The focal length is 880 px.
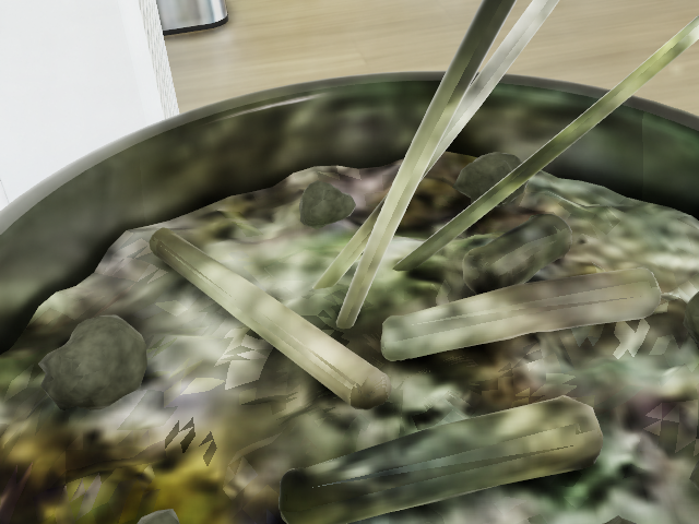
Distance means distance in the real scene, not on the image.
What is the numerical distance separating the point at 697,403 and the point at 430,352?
0.058 meters

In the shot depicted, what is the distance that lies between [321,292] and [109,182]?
0.223 ft

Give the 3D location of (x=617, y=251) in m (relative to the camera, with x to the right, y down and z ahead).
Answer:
(0.073, -0.003, 0.241)

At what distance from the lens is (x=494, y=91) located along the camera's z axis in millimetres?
263

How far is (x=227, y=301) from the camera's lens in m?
0.219

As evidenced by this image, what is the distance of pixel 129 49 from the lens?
2.448ft

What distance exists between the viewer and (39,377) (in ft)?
0.703

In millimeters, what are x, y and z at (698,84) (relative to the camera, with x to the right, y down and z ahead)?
(829, -422, 2096)

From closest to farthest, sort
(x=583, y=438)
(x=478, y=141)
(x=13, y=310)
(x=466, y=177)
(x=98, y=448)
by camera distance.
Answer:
(x=583, y=438)
(x=98, y=448)
(x=13, y=310)
(x=466, y=177)
(x=478, y=141)

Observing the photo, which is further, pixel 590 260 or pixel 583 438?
pixel 590 260

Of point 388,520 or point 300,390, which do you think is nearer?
point 388,520

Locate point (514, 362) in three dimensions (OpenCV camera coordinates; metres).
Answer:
(0.038, 0.023, 0.204)

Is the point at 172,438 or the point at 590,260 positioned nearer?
the point at 172,438

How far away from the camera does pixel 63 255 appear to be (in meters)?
0.242

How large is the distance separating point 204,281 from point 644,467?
0.376 feet

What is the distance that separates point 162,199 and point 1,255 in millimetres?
61

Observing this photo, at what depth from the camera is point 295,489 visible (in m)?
0.165

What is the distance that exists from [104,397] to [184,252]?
5.2 cm

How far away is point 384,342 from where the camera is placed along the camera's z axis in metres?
0.202

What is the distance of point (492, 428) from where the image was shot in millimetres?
169

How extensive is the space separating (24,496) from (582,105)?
17.8 centimetres

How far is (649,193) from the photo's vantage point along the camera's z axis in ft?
0.855

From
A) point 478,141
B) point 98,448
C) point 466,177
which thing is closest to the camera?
point 98,448
